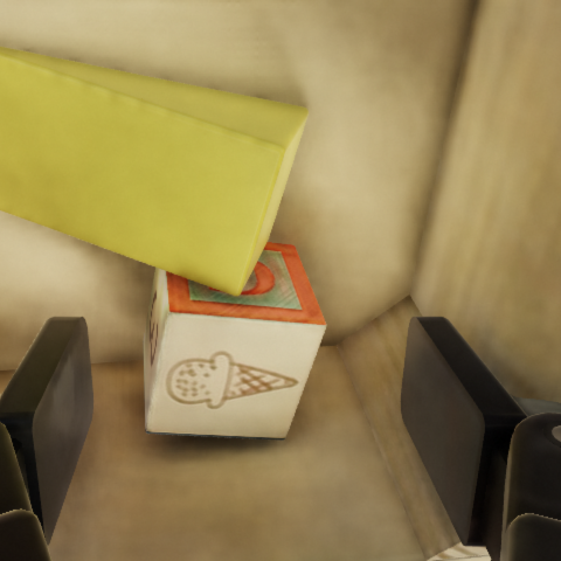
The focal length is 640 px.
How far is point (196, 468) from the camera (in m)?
0.13
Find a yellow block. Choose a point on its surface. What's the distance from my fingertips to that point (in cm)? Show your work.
Where the fingertips would meet: at (246, 348), depth ≈ 12.8 cm
Yellow block: at (120, 136), depth ≈ 10.7 cm
Ahead = object depth - fingertip depth = 10.7 - 12.8 = -2.1 cm
Right of the fingertips ≈ -2.2 cm
Down from the fingertips ≈ -3.8 cm
Total distance = √(ahead² + right² + down²) = √((-2.1)² + (-2.2)² + (-3.8)²) = 4.9 cm
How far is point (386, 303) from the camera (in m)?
0.15
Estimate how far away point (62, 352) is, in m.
0.10
